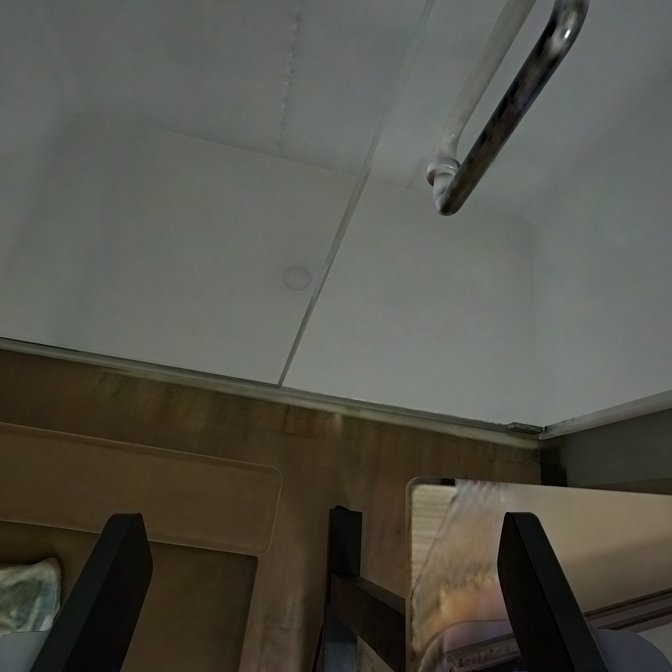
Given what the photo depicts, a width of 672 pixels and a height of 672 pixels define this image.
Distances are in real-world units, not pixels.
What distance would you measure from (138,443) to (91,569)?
1.224 meters

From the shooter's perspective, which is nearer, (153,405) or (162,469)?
(162,469)

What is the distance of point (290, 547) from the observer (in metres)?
1.209

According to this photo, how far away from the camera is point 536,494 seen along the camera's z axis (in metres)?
0.585

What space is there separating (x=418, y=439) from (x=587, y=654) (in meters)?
1.324

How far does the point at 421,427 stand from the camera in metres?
1.387

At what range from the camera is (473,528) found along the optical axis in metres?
0.556

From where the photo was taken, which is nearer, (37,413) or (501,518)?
(501,518)

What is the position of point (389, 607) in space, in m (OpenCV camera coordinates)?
(0.079, 0.401, 0.722)

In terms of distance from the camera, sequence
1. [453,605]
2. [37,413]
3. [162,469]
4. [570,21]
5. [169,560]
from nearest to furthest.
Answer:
[570,21]
[453,605]
[162,469]
[169,560]
[37,413]

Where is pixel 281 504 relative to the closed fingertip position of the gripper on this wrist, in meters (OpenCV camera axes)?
(-0.135, 0.382, 1.108)

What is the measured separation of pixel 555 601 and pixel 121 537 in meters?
0.090

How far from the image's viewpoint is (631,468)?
1.108m

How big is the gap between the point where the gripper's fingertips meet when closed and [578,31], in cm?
33.1

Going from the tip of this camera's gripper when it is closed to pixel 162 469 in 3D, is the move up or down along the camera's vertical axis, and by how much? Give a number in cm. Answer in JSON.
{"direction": "down", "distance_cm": 11.0}

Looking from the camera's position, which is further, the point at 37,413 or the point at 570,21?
the point at 37,413

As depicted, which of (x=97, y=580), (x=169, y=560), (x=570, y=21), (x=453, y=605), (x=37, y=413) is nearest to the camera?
(x=97, y=580)

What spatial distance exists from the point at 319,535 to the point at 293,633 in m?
0.221

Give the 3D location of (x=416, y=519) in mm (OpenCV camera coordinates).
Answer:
(89, 205, 546)

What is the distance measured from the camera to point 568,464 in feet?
4.332

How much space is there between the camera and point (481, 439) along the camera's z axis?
141.2 cm

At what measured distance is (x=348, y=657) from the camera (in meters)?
1.068

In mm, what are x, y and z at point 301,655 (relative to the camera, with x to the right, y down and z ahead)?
(-81, 740, 1134)

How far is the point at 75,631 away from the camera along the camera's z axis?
8.8cm

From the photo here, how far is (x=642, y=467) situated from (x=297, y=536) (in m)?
0.812

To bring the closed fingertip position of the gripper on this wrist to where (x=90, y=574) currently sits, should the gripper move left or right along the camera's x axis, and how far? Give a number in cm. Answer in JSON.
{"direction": "left", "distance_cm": 4.6}

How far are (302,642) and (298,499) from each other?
0.319 m
